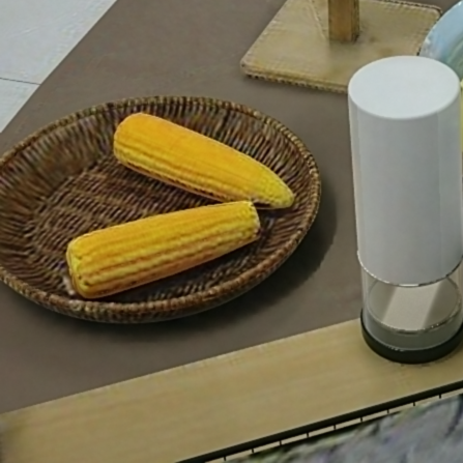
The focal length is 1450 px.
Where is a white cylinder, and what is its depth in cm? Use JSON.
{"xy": [427, 160], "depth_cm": 78.0}
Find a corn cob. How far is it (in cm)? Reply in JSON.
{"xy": [136, 256], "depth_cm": 111.5}
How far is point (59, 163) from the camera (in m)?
1.278
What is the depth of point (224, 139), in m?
1.300
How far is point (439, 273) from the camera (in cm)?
82.8
